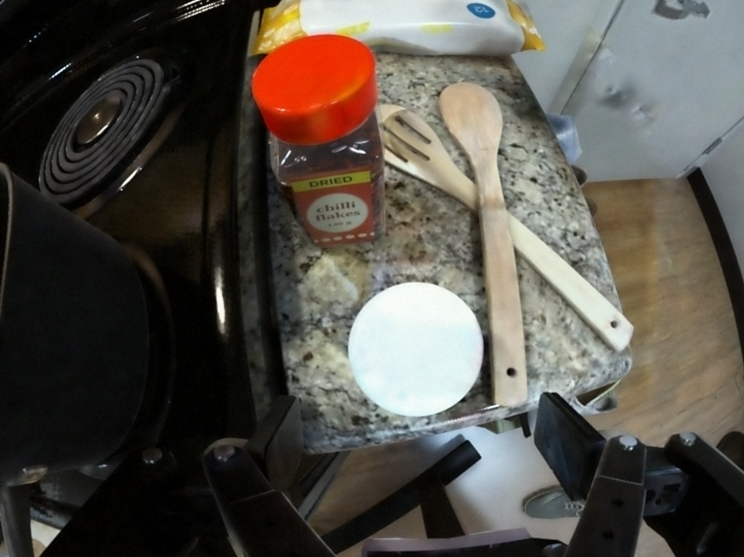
the move, not forward, that aims the claw at the white plastic packet near (388,18), in m? Return JSON. Positive means right and down.

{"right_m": -0.014, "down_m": -0.285}

if the hand moves 0.1 m straight ahead, does it still fall short of the white plastic packet near (388,18)
Return JSON.

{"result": true}

how far left right up down to get on the wooden spoon near (505,327)
Use m. Return JSON. Positive means right and down.

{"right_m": 0.067, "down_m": -0.005}

remaining end effector advance to the stove burner coil near (120,116), in m? Return JSON.

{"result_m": 0.127}

